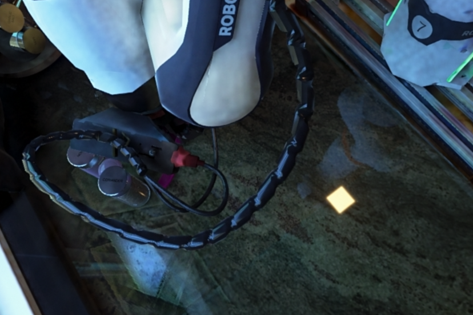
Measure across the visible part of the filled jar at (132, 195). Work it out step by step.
Real size ≈ 4.1 cm
Endpoints: (127, 204), (141, 181)
Size in pixels = √((141 - 127)² + (204 - 181)²) = 27 px
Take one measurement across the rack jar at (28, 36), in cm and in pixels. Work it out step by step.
Real size ≈ 4.3 cm
Endpoints: (25, 52), (31, 27)
Size in pixels = √((31 - 25)² + (52 - 27)²) = 26 px
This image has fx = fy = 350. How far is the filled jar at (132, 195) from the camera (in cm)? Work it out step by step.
Depth = focal length · real size / size in pixels = 350 · 4.1 / 27 = 53.1 cm
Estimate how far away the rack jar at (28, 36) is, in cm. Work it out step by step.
Depth = focal length · real size / size in pixels = 350 · 4.3 / 26 = 57.9 cm
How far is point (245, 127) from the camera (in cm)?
59.2
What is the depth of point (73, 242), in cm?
55.8
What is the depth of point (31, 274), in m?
0.548
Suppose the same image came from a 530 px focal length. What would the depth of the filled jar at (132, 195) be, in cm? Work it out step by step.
Depth = focal length · real size / size in pixels = 530 · 4.1 / 27 = 80.5 cm
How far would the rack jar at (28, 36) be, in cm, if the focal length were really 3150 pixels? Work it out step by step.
Depth = focal length · real size / size in pixels = 3150 · 4.3 / 26 = 521.0 cm
